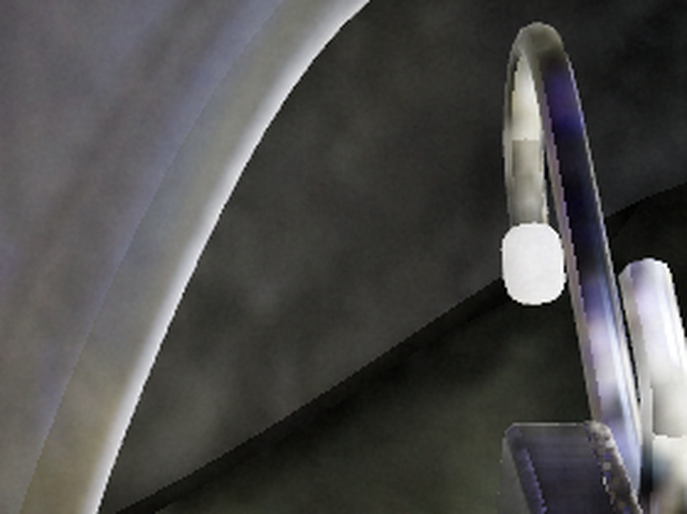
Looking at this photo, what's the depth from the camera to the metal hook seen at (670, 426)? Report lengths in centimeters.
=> around 14.6 centimeters
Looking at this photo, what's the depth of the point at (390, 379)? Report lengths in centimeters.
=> around 24.5 centimeters
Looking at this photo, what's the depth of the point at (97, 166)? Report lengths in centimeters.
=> around 16.7 centimeters
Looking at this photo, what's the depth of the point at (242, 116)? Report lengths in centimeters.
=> around 17.5 centimeters
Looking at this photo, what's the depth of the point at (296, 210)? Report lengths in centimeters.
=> around 23.4 centimeters
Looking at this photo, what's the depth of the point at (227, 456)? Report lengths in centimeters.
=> around 23.6 centimeters
